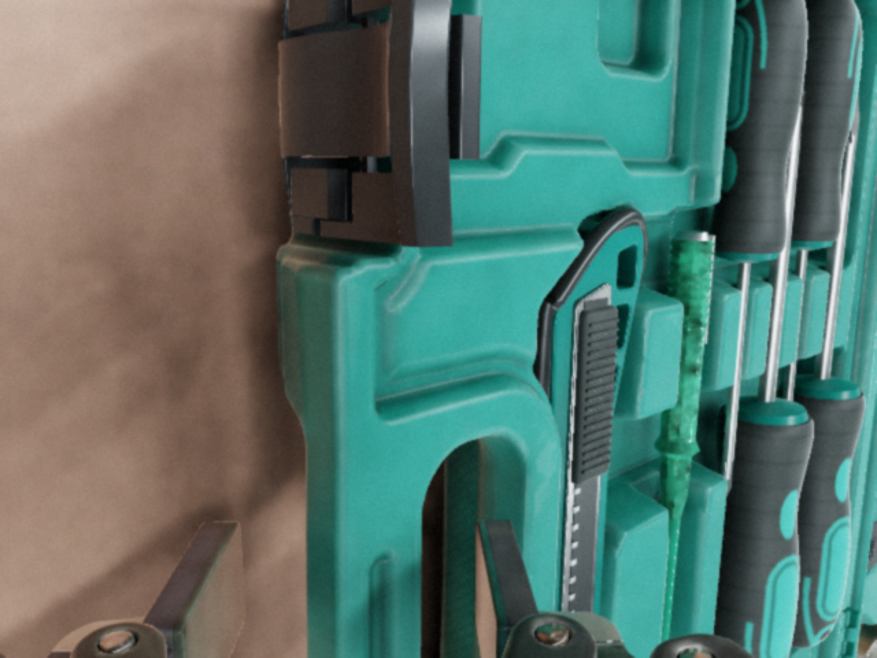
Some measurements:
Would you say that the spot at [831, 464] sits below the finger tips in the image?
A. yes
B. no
B
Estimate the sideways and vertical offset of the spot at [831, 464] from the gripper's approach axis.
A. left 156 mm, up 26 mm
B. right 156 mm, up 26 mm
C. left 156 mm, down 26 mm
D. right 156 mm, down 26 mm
D
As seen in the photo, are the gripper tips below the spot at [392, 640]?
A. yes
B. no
B
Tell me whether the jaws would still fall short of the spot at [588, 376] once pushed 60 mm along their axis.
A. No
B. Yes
A
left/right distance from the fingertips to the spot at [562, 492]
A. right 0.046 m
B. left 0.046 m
A
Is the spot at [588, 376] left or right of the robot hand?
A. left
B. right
B
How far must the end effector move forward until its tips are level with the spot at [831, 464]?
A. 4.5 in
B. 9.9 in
A
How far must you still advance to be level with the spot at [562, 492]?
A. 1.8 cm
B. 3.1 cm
B
